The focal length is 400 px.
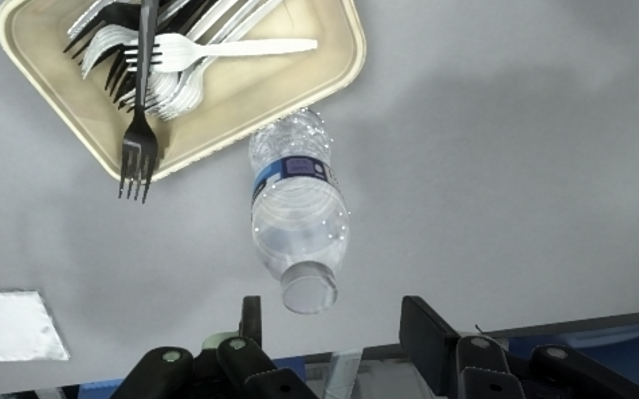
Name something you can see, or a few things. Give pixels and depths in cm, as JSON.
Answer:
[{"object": "clear water bottle", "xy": [316, 218], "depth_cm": 22.3}, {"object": "white plastic fork", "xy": [227, 27], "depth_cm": 30.7}, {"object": "black fork", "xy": [140, 132], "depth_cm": 30.7}]

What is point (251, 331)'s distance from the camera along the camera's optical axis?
0.410 feet

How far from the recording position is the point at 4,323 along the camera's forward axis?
1.446 feet

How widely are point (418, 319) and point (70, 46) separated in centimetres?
30.5

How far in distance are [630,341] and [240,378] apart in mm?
1112

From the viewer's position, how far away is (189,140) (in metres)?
0.325

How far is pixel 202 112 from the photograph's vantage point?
337 millimetres

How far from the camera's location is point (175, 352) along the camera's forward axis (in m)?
0.104

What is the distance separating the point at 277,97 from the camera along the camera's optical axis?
1.035ft

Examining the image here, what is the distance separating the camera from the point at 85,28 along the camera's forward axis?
28.5cm

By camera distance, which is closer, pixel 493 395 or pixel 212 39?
pixel 493 395

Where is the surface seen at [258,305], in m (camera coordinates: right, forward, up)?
(-0.024, 0.144, -0.040)

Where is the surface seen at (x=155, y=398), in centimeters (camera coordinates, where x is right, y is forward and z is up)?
(-3.9, 8.6, -4.6)

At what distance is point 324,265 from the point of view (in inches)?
8.21

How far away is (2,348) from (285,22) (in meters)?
0.536

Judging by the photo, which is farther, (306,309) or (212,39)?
(212,39)

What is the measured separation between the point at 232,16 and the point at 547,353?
11.19 inches

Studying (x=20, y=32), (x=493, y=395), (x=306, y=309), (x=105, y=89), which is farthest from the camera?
(x=105, y=89)
